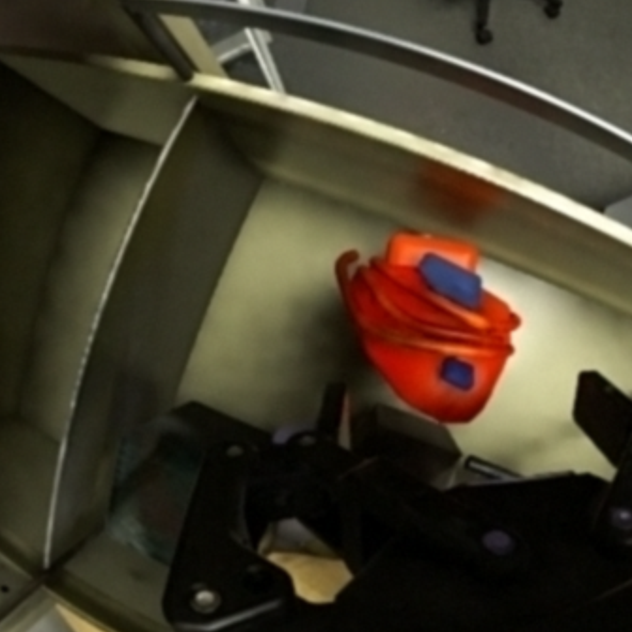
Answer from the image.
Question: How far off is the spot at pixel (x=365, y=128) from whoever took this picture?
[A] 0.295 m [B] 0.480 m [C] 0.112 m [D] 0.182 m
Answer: [D]

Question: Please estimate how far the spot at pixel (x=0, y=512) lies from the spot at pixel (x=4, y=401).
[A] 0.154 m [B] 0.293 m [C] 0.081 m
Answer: [A]

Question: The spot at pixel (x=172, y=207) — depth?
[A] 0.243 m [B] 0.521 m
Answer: [A]

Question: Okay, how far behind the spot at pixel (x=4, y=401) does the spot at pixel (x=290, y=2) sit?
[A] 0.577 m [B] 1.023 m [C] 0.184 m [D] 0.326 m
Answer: [B]

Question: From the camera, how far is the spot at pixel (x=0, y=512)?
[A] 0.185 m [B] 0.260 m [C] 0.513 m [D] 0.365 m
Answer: [B]

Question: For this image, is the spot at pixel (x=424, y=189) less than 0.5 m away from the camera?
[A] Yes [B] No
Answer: [A]

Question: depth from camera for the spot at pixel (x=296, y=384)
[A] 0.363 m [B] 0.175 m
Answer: [A]

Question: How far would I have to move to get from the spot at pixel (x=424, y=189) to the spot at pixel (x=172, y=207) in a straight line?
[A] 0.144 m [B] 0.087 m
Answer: [A]

